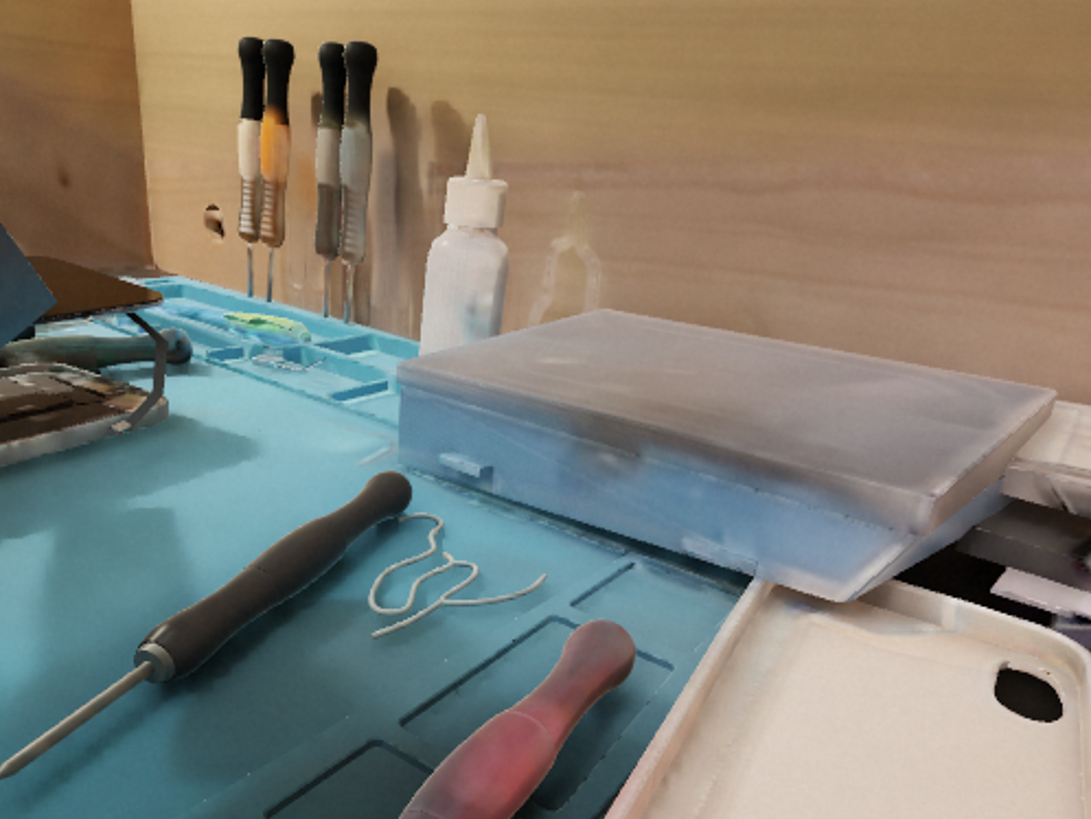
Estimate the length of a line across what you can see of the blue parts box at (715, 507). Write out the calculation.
True size ≈ 17.4 cm
Edges: (397, 460), (948, 543)
Apparent size = sqrt((948 - 397)^2 + (543 - 460)^2) = 557 px
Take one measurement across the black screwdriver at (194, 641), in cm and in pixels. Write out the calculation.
True size ≈ 1.2 cm
Edges: (175, 613), (207, 659)
Apparent size = sqrt((207 - 175)^2 + (659 - 613)^2) = 56 px
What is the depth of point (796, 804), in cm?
15.9
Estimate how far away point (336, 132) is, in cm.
44.0
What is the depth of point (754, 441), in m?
0.234
